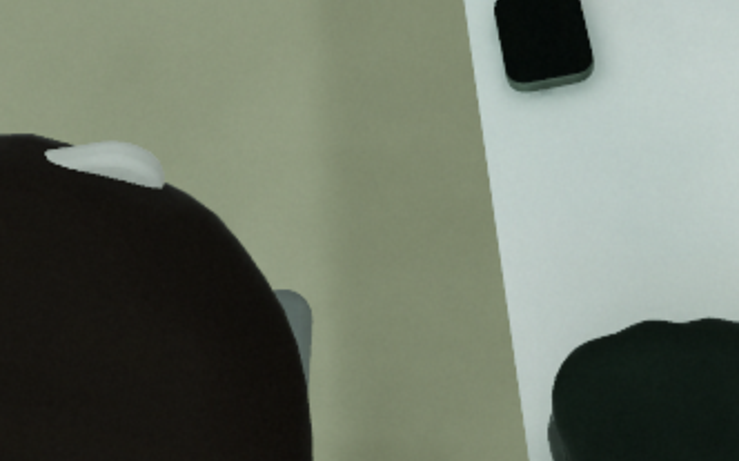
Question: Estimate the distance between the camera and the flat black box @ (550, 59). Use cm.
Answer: 113.1 cm

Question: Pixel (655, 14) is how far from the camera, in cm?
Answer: 115.6 cm

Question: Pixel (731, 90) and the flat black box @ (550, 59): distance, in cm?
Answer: 14.3 cm

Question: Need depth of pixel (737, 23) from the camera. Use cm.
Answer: 113.4 cm

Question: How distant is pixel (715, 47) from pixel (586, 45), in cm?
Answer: 10.2 cm

